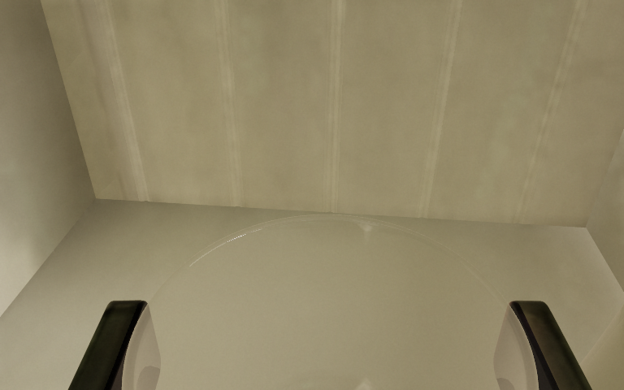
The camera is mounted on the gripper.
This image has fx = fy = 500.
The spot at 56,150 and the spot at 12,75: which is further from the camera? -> the spot at 56,150
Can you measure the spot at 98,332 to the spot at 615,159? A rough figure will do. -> 32 centimetres
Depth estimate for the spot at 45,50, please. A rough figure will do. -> 30 centimetres
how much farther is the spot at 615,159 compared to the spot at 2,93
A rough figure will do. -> 4 centimetres
